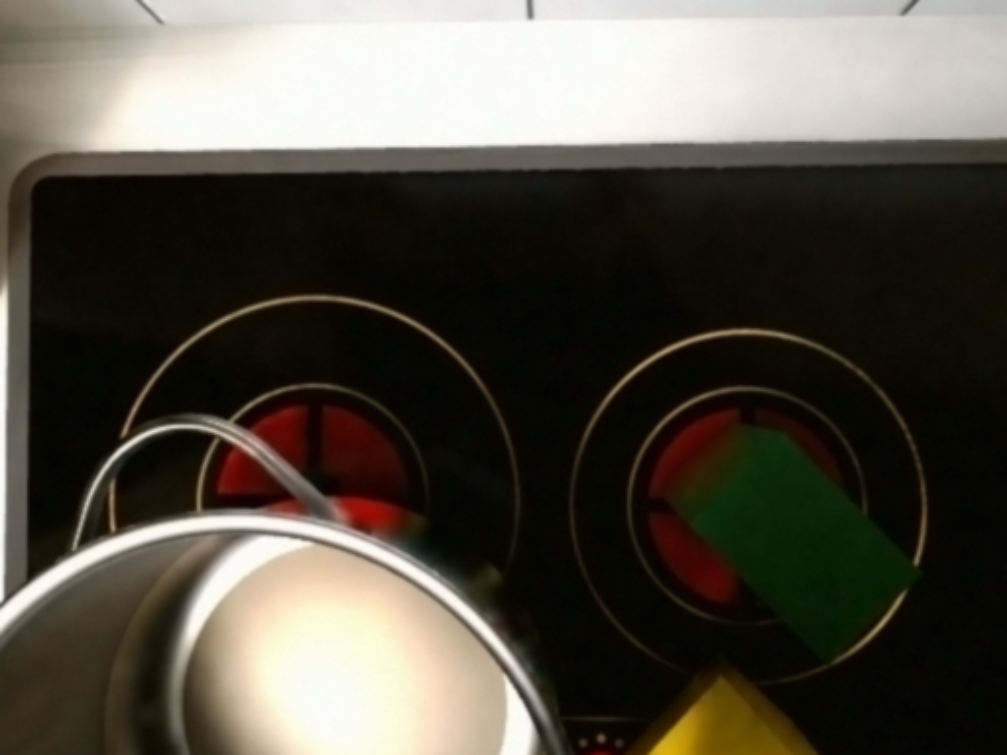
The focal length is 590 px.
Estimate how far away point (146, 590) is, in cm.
14.1
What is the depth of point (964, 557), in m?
0.150
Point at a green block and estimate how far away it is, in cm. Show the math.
Location: (821, 586)
Endpoints: (742, 579), (836, 485)
Span in the image = √((836 − 742)² + (579 − 485)²) = 133 px
Physical span ≈ 2.6 cm
Depth = focal length × physical span ÷ span in the image = 590 × 2.6 ÷ 133 = 11.5 cm
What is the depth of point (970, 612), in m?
0.149
